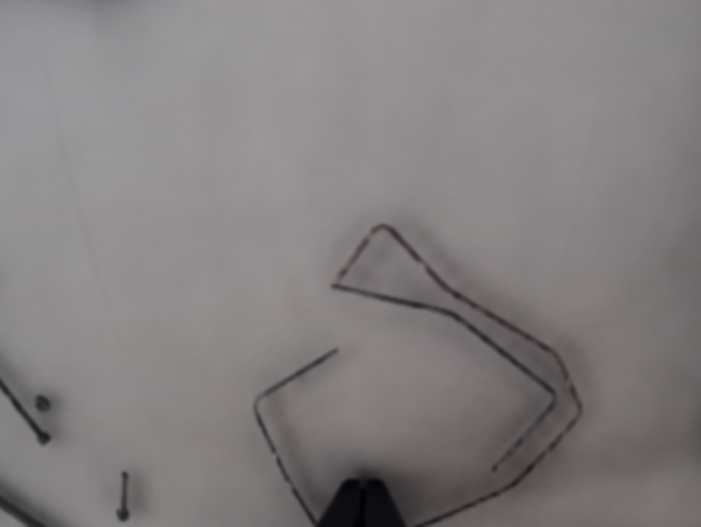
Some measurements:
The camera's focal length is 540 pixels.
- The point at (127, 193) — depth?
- ~8.6cm.
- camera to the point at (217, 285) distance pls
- ~9.1cm.
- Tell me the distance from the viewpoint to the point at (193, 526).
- ~11.1cm.
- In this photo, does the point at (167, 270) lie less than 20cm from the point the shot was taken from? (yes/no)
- Yes.
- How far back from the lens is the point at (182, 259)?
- ~8.9cm.
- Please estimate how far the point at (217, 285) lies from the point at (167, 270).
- ~0.9cm.
